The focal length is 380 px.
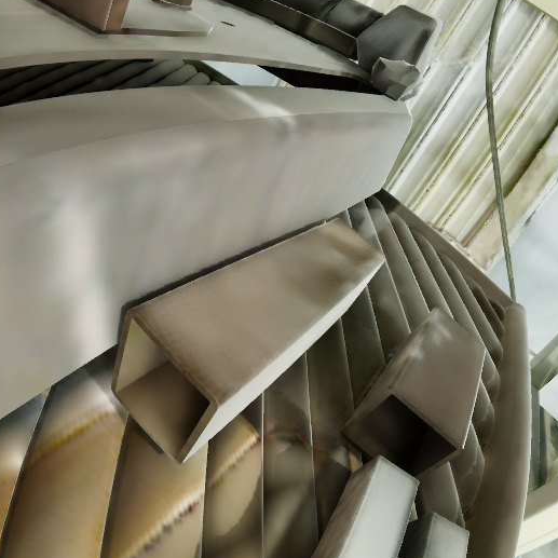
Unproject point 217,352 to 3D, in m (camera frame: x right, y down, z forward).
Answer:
(-0.011, 0.013, 0.064)

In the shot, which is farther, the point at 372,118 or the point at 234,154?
the point at 372,118

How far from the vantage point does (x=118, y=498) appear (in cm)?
6.6

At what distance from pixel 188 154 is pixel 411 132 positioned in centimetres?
131.2

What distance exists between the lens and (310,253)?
0.104 m

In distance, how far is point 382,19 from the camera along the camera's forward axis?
18.3 cm

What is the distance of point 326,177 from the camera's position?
0.363 feet

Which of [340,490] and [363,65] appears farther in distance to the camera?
[363,65]

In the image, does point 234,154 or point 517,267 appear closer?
point 234,154

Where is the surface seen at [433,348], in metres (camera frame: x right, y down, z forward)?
(0.047, 0.021, 0.107)

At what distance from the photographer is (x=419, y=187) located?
1.228 m

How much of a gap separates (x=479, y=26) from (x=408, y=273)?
1.250 metres

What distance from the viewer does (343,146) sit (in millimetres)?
107

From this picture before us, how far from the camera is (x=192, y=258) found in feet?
0.249

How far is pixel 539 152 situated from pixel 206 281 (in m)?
1.292

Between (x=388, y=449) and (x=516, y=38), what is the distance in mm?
1357

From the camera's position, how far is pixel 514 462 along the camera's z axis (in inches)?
4.31
